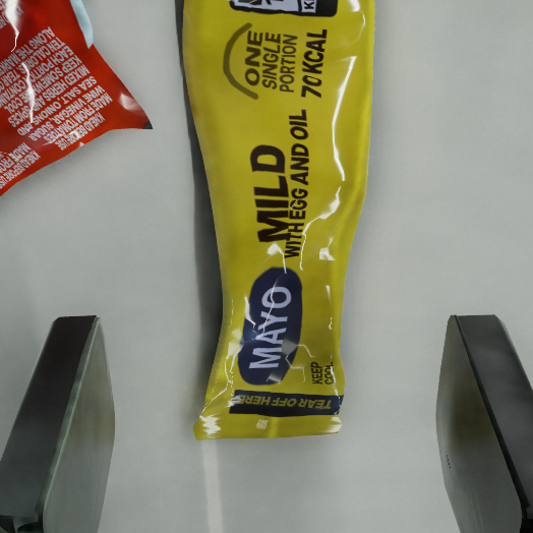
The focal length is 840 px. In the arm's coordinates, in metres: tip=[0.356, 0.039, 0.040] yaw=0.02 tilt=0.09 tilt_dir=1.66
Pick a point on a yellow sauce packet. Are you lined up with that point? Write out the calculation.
Yellow sauce packet: at (283, 51)
Where the gripper would land: (278, 278)
Error right in the image ≈ 0.001 m
Error up in the image ≈ 0.039 m
Image right, in the arm's axes = (cos(yaw), sin(yaw)) = (cos(0.02), sin(0.02)) = (1.000, 0.020)
Image up, in the arm's axes = (-sin(yaw), cos(yaw)) = (-0.020, 1.000)
Move = error right · image right + error up · image up = 0.001 · (1.000, 0.020) + 0.039 · (-0.020, 1.000) = (0.000, 0.039) m
New position = tip + move = (0.356, 0.039) + (0.000, 0.039) = (0.356, 0.078) m
Length of the move = √(0.000² + 0.039²) = 0.039 m
Lined up (within 0.02 m)? 0.039 ≥ 0.02, so no
